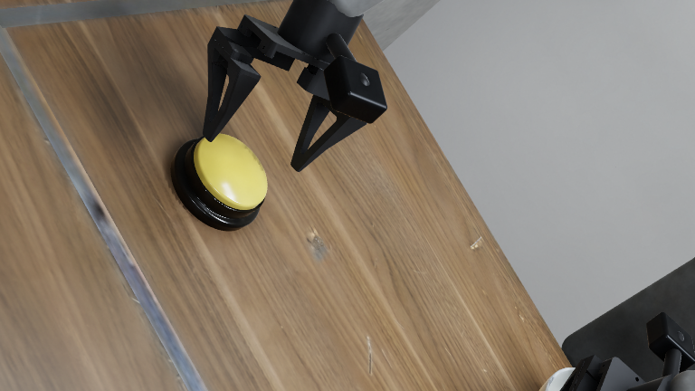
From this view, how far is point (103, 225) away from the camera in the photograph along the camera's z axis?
3.561ft

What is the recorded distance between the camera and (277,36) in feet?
3.657

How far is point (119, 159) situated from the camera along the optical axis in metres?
1.136

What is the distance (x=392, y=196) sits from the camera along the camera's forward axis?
135.8cm

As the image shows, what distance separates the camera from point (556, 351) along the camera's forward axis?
1402mm

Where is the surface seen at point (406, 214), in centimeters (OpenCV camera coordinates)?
(5.8, 1.8, 135.9)

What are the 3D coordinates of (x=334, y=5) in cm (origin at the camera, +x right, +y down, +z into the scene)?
(-1.0, -15.0, 110.2)

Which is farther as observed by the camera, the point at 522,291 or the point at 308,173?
the point at 522,291

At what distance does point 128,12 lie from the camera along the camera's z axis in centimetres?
124.2

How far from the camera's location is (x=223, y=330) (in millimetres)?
1111

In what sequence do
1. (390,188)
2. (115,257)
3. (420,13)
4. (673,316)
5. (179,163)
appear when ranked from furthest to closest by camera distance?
(420,13)
(673,316)
(390,188)
(179,163)
(115,257)

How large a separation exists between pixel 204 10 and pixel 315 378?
383 mm

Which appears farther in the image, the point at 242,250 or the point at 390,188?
the point at 390,188

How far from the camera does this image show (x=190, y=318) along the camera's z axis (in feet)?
3.591

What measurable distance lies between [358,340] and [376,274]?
86 mm

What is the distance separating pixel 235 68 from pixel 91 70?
154 millimetres

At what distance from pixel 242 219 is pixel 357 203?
17.1 cm
